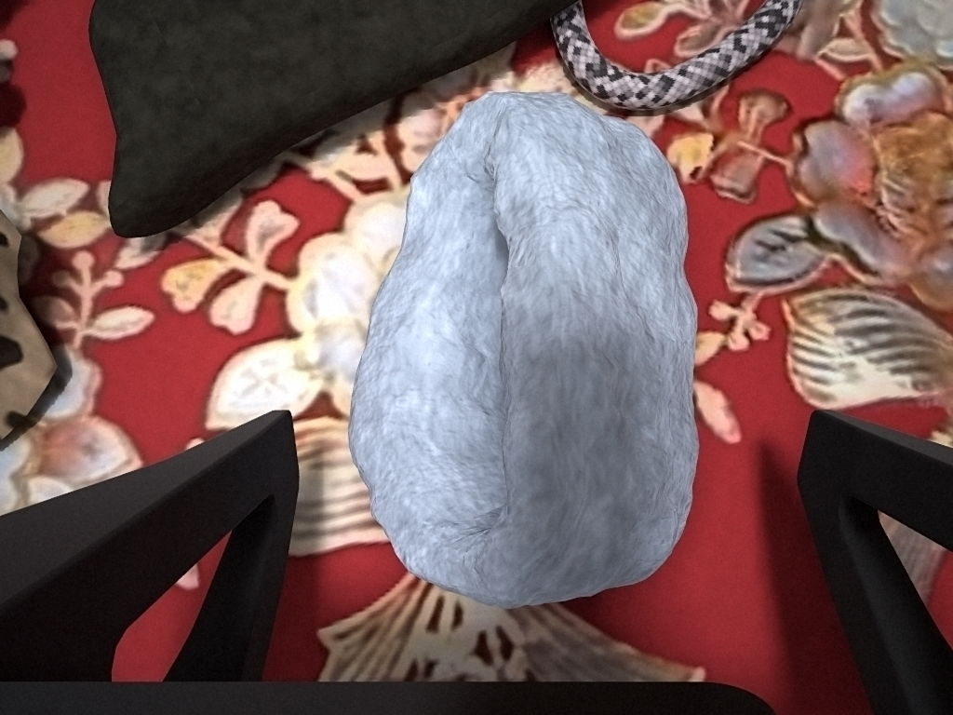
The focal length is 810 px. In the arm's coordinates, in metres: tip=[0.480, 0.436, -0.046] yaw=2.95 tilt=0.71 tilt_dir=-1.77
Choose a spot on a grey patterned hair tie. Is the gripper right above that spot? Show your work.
Grey patterned hair tie: pixel (756, 33)
Where the gripper would land: (545, 449)
Gap right in the image ≈ 0.046 m
Gap up in the image ≈ 0.086 m
Image right, in the arm's axes = (cos(yaw), sin(yaw)) = (cos(2.95), sin(2.95)) = (-0.982, 0.190)
Image up, in the arm's axes = (-sin(yaw), cos(yaw)) = (-0.190, -0.982)
Move = gap right × image right + gap up × image up = 0.046 × (-0.982, 0.190) + 0.086 × (-0.190, -0.982) = (-0.062, -0.076) m
Goal = tip + move = (0.480, 0.436) + (-0.062, -0.076) = (0.418, 0.360) m
Distance to move = √((-0.062)² + (-0.076)²) = 0.098 m
Lined up (within 0.02 m)? 0.098 ≥ 0.02, so no
